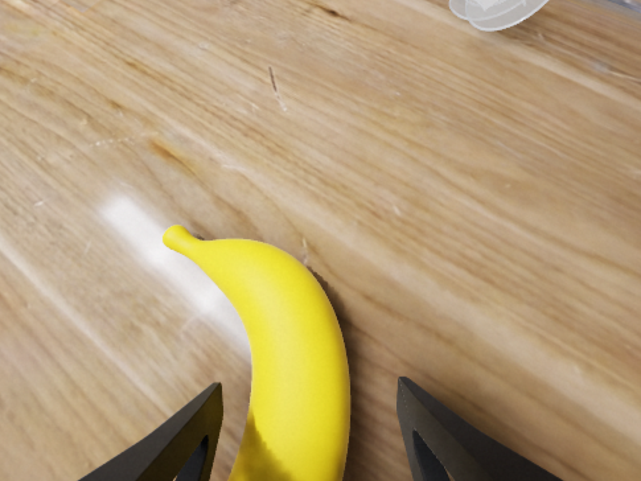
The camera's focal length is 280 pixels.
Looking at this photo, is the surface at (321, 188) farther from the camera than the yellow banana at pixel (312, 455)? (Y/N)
Y

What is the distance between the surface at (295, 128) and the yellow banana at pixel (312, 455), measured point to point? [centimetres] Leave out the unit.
14.9

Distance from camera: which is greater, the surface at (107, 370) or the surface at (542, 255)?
surface at (542, 255)

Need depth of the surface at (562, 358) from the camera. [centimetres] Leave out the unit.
13.9

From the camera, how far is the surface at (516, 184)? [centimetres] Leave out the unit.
15.9

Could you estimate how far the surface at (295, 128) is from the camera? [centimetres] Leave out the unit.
16.2

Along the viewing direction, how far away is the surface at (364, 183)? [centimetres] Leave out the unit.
15.5

